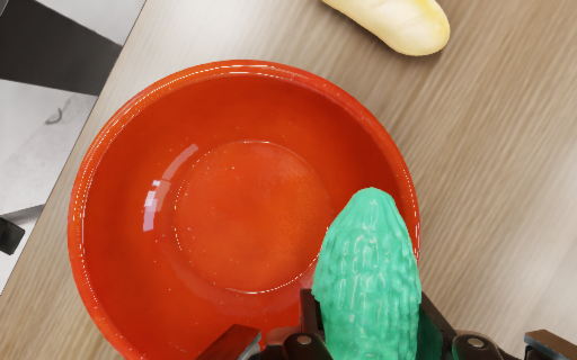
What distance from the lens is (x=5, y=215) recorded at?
338 millimetres

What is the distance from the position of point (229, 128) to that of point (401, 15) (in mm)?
105

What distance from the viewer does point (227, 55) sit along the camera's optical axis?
0.734 ft

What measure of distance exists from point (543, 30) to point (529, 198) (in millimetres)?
96

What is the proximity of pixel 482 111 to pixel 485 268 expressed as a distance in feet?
0.306

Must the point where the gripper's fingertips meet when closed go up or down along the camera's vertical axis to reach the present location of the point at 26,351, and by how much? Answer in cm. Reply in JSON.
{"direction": "down", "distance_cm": 5.0}

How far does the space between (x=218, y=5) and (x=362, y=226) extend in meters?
0.153

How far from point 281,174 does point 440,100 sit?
0.100 m

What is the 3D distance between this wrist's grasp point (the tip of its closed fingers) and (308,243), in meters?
0.073

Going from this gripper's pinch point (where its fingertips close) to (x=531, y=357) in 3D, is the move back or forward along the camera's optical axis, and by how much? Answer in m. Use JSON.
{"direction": "back", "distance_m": 0.052}

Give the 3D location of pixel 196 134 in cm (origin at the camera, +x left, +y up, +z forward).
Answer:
(4.9, 2.4, 21.3)

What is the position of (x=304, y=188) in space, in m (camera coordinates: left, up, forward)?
(-0.009, -0.005, 0.228)

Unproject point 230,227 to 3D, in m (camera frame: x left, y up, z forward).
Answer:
(0.033, -0.028, 0.230)

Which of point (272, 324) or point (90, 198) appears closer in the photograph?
point (90, 198)

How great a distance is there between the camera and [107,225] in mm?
194

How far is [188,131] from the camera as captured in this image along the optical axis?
8.21 inches

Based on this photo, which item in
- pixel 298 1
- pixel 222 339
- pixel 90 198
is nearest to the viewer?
pixel 222 339

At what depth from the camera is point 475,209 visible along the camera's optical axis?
23.6cm

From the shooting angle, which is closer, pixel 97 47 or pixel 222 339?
pixel 222 339

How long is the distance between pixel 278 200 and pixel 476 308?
0.138 metres

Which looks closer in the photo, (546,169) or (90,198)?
(90,198)

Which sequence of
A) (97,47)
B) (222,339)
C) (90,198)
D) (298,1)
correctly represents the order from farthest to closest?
(97,47), (298,1), (90,198), (222,339)

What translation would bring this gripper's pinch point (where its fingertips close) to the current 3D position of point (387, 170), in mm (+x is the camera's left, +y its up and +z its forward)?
(-16, 58, 20)

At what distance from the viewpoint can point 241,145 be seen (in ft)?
0.739

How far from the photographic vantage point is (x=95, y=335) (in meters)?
0.240

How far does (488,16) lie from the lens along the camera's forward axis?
22.4 centimetres

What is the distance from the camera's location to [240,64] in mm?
172
